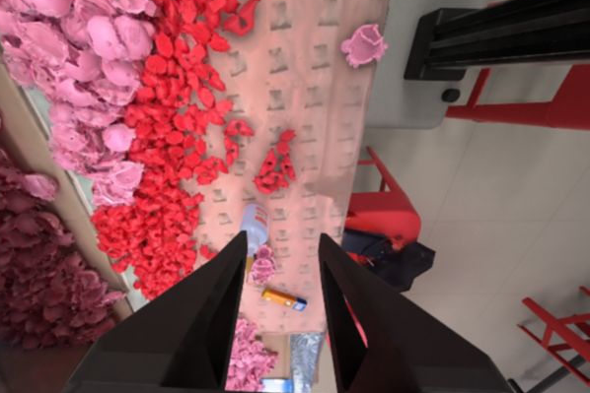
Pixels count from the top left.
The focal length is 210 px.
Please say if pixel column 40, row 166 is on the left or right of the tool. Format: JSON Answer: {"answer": "left"}
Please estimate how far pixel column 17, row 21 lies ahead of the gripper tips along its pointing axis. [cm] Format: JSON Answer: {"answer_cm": 9.1}
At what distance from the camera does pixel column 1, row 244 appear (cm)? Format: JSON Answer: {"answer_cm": 27.1}
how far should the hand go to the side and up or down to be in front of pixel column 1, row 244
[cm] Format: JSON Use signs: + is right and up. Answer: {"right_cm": -35.9, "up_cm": -11.3}
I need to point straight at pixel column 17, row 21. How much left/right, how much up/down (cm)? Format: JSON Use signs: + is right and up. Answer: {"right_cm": -18.7, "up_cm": 11.2}
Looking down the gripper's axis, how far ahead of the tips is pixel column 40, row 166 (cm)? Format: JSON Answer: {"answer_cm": 12.6}
